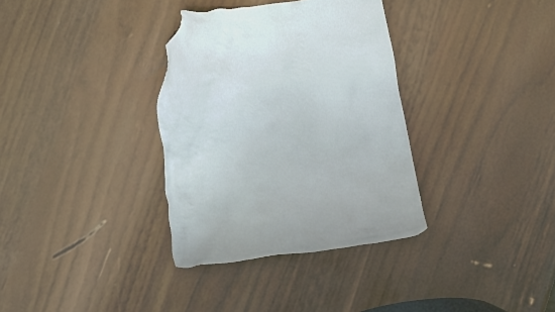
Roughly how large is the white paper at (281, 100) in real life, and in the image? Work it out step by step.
Physical size ~ 15.4 cm
Opposite edges: (269, 4), (301, 253)
Apparent size = sqrt((301 - 269)**2 + (253 - 4)**2) = 251 px
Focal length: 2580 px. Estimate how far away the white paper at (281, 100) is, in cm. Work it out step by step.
Distance from the camera = focal length * physical size / apparent size = 2580 * 15.4 / 251 = 158.3 cm
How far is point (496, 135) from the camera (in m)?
1.545
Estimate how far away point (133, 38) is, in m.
1.564
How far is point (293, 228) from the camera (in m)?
1.531
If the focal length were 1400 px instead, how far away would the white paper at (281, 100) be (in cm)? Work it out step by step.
Distance from the camera = focal length * physical size / apparent size = 1400 * 15.4 / 251 = 85.9 cm
